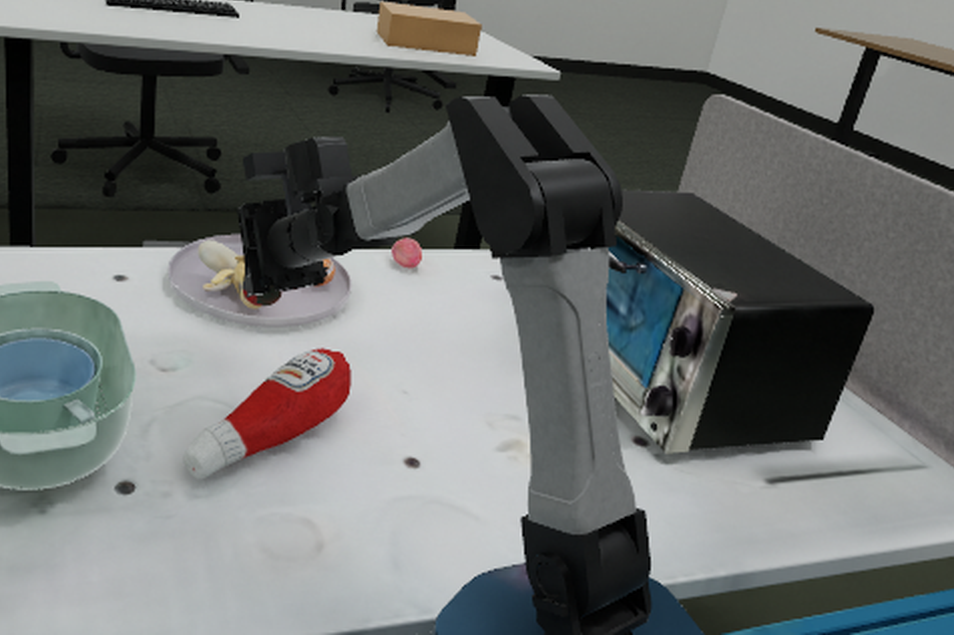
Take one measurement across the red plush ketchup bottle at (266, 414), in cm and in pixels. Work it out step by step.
Actual size ≈ 6.4 cm
Endpoints: (251, 392), (285, 441)
Size in pixels = √((285 - 251)² + (441 - 392)²) = 60 px
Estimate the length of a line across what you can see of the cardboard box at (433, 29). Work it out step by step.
Actual size ≈ 29.9 cm
Endpoints: (377, 22), (479, 36)
Size in pixels = √((479 - 377)² + (36 - 22)²) = 103 px
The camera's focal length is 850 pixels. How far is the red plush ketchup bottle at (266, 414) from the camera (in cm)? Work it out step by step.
Distance = focal length × actual size / size in pixels = 850 × 6.4 / 60 = 90.7 cm
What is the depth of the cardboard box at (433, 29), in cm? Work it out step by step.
Distance = focal length × actual size / size in pixels = 850 × 29.9 / 103 = 246.7 cm
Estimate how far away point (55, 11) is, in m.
2.138
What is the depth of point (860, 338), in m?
1.028
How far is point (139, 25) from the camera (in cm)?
213.5
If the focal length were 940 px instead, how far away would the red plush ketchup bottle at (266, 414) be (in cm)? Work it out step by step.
Distance = focal length × actual size / size in pixels = 940 × 6.4 / 60 = 100.3 cm
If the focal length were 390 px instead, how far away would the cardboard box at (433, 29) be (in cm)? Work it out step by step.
Distance = focal length × actual size / size in pixels = 390 × 29.9 / 103 = 113.2 cm
